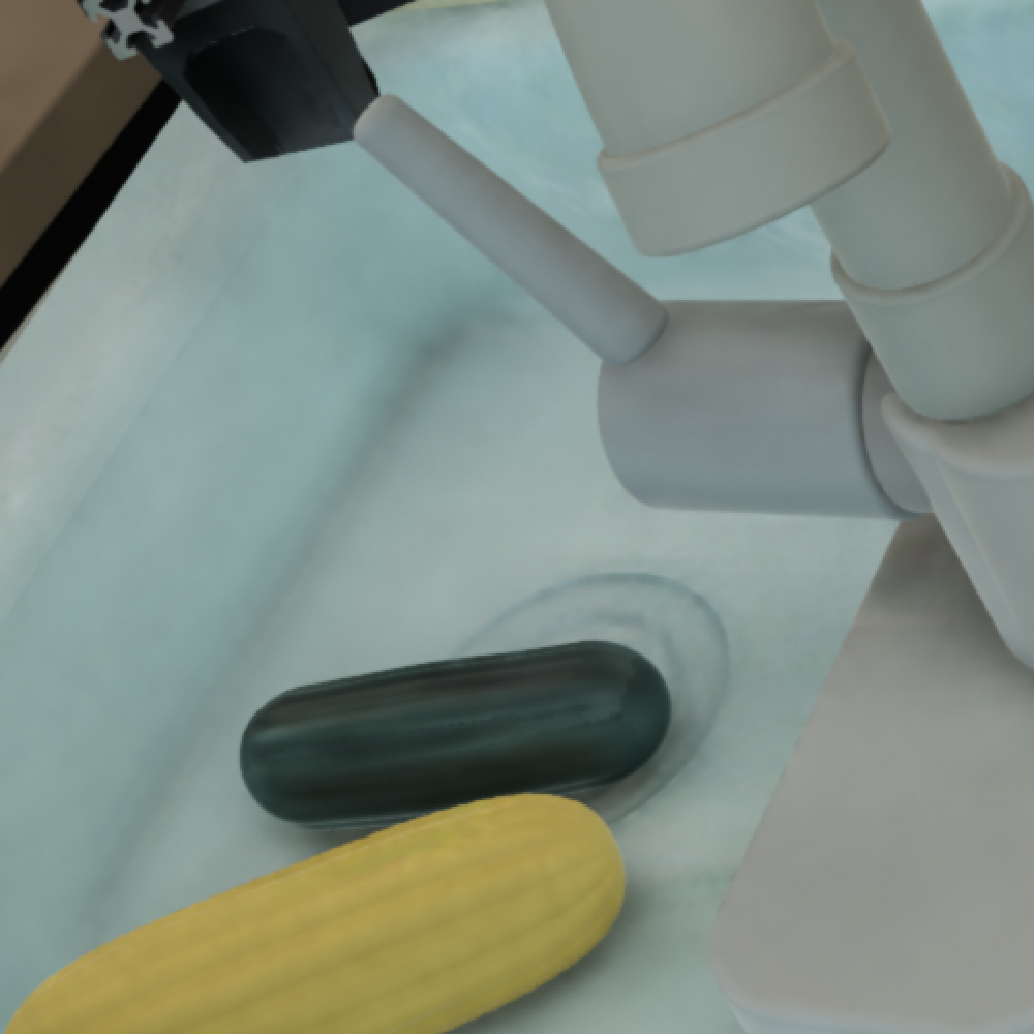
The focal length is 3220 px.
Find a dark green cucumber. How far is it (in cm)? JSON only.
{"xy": [300, 776], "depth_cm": 49.9}
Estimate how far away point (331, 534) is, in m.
0.573
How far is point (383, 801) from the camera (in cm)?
49.7
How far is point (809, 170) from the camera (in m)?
0.241
